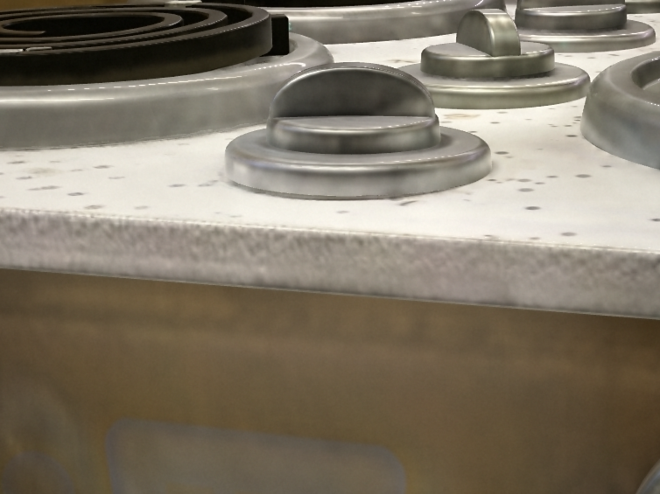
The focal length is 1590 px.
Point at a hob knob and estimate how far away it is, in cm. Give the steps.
Location: (311, 123)
Endpoints: (269, 108), (435, 108)
Apparent span = 435 - 269 = 166 px
Actual span ≈ 3.3 cm
Distance = focal length * actual span / apparent span = 1590 * 3.3 / 166 = 31.6 cm
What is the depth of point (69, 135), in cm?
35.0
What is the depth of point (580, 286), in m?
0.265
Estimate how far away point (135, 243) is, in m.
0.290
